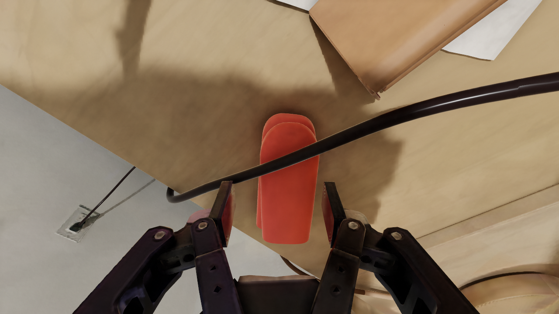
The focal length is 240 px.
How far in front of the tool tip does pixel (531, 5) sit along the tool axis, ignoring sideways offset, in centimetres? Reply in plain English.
1.2 cm forward.
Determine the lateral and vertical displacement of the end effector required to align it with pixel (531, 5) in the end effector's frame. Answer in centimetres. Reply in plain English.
The in-plane displacement from the gripper axis to pixel (531, 5) amounts to 13.4 cm to the right and 10.9 cm up.
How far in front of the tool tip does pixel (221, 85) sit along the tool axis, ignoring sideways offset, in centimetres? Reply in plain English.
2.7 cm forward.
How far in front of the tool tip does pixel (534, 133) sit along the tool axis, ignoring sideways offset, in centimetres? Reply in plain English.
2.7 cm forward.
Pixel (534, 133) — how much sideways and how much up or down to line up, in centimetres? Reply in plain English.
Approximately 18.9 cm to the right and 3.1 cm up.
